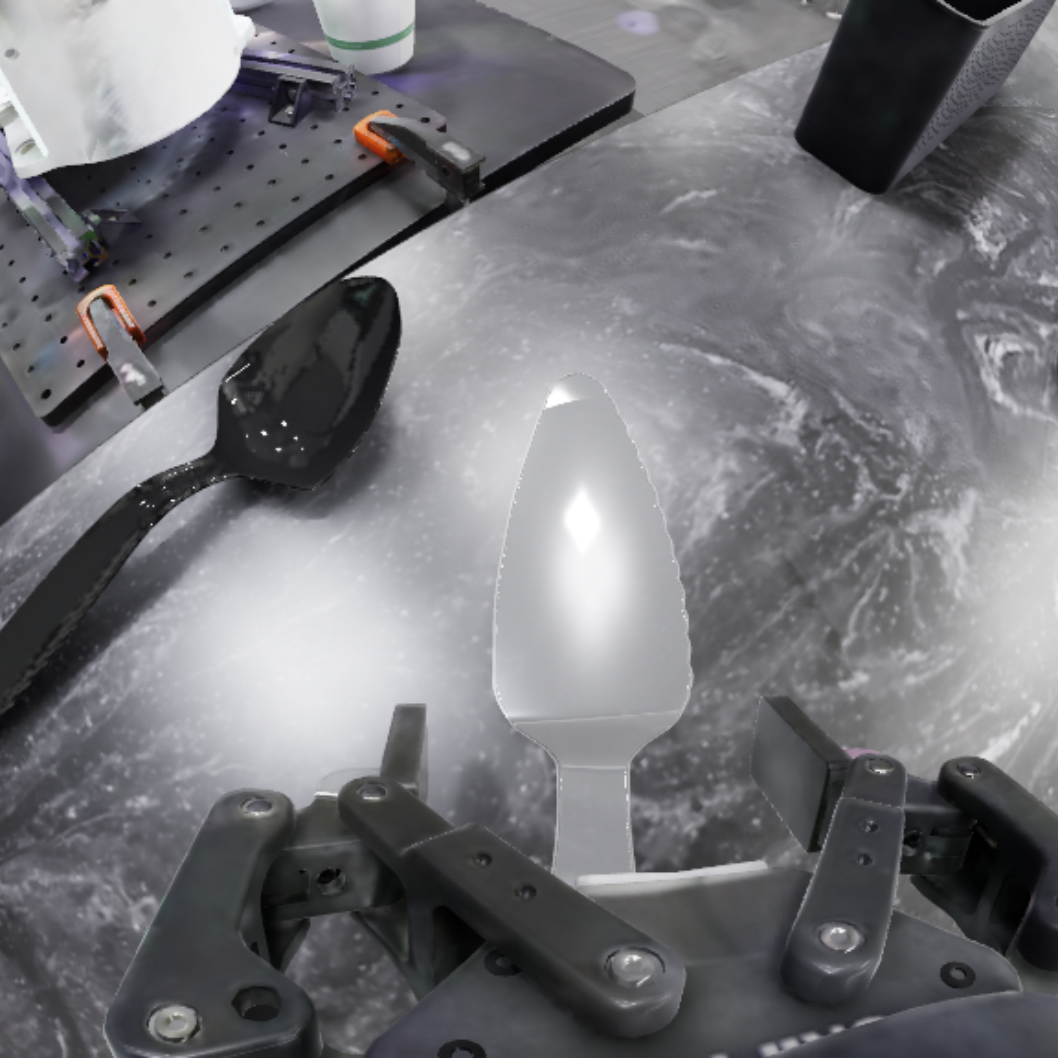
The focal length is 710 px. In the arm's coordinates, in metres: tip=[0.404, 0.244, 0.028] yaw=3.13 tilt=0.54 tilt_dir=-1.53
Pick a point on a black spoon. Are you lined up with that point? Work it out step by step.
Black spoon: at (320, 349)
Where the gripper would land: (575, 728)
Offset right in the image ≈ -0.080 m
Offset up in the image ≈ 0.124 m
Image right, in the arm's axes = (cos(yaw), sin(yaw)) = (cos(3.13), sin(3.13)) = (-1.000, 0.012)
Image up, in the arm's axes = (-sin(yaw), cos(yaw)) = (-0.012, -1.000)
Move = offset right * image right + offset up * image up = -0.080 * (-1.000, 0.012) + 0.124 * (-0.012, -1.000) = (0.079, -0.125) m
New position = tip + move = (0.404, 0.244) + (0.079, -0.125) = (0.483, 0.119) m
Distance to move = sqrt(0.079^2 + (-0.125)^2) = 0.148 m
Lined up (within 0.02 m)? 0.148 >= 0.02, so no
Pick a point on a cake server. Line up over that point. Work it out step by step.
Cake server: at (612, 697)
Where the gripper would land: (575, 728)
Offset right in the image ≈ 0.011 m
Offset up in the image ≈ 0.009 m
Image right, in the arm's axes = (cos(yaw), sin(yaw)) = (cos(3.13), sin(3.13)) = (-1.000, 0.012)
Image up, in the arm's axes = (-sin(yaw), cos(yaw)) = (-0.012, -1.000)
Move = offset right * image right + offset up * image up = 0.011 * (-1.000, 0.012) + 0.009 * (-0.012, -1.000) = (-0.011, -0.009) m
New position = tip + move = (0.404, 0.244) + (-0.011, -0.009) = (0.393, 0.235) m
Distance to move = sqrt((-0.011)^2 + (-0.009)^2) = 0.014 m
Already lined up (within 0.02 m)? 0.014 < 0.02, so yes
